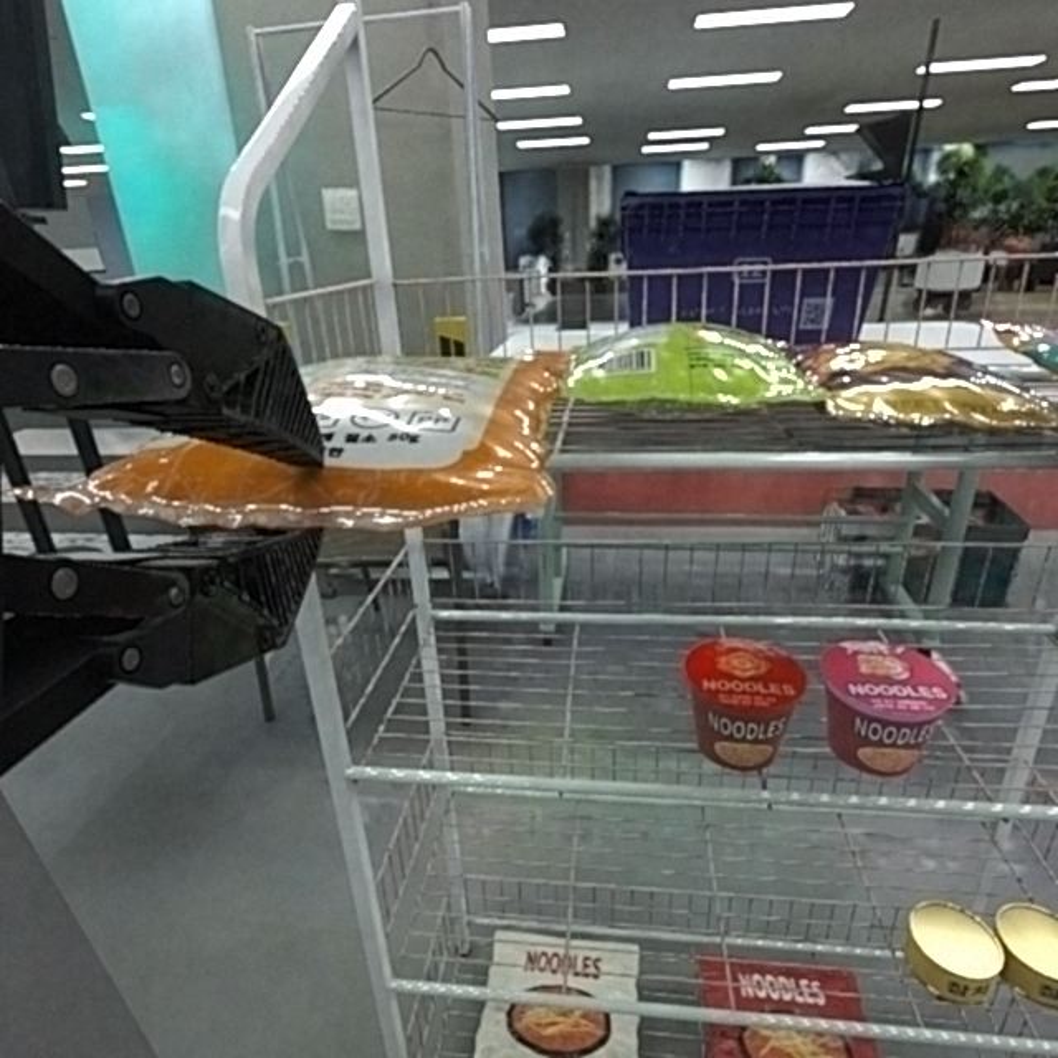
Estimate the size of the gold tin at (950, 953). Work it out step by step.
Real span ~ 8.4 cm
Edges: (935, 995), (966, 912)
Span in pixels = sqrt((966 - 935)**2 + (995 - 912)**2) = 89 px
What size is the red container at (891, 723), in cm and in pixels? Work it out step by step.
Real span ~ 10.5 cm
Edges: (845, 763), (903, 648)
Span in pixels = sqrt((903 - 845)**2 + (763 - 648)**2) = 129 px
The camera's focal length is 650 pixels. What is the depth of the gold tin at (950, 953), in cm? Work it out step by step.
Depth = focal length * real span / span in pixels = 650 * 8.4 / 89 = 61.3 cm
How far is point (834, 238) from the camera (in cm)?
129.8
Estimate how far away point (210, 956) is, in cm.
99.6
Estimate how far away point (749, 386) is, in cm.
39.5
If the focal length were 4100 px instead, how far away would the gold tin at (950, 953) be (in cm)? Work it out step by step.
Depth = focal length * real span / span in pixels = 4100 * 8.4 / 89 = 387.0 cm
